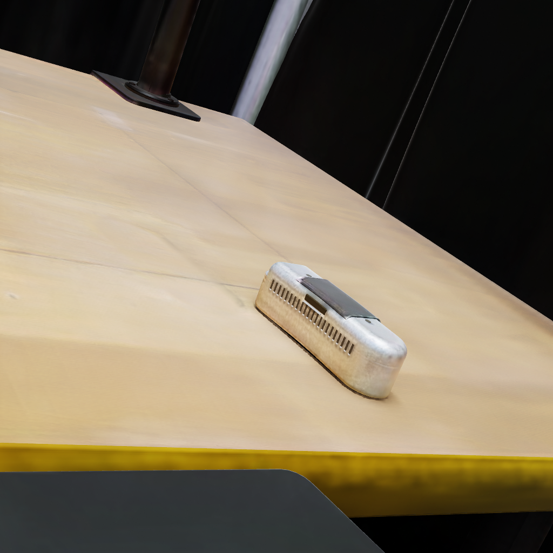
The small silver bar seen at (310, 318) is how far from the camera?
Answer:
Roughly 423 mm.
Point (181, 183) is how far from the camera?
Answer:
Roughly 626 mm.
Point (552, 277) is how far from the camera?
Answer:
Roughly 733 mm.
Point (54, 125) is how far from the camera?
Answer:
Roughly 640 mm.
Point (363, 429) is how far from the camera?
Answer:
Roughly 369 mm.
